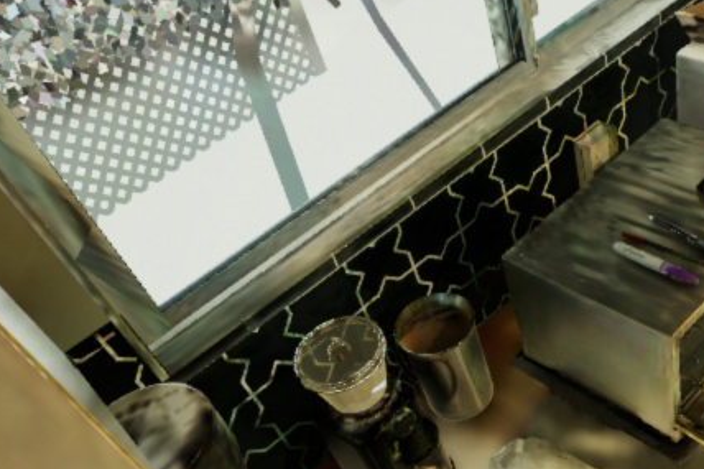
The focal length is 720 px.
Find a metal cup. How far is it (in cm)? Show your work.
Pixel: (466, 379)
Opposite edges: (424, 296), (455, 420)
Size in the image = sqrt((455 - 424)^2 + (420 - 296)^2) = 128 px
Physical size: about 21.4 cm
Depth = focal length * physical size / size in the image = 720 * 21.4 / 128 = 120.4 cm
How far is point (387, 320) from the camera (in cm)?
118.0
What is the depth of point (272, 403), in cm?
109.0
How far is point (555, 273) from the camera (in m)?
1.032
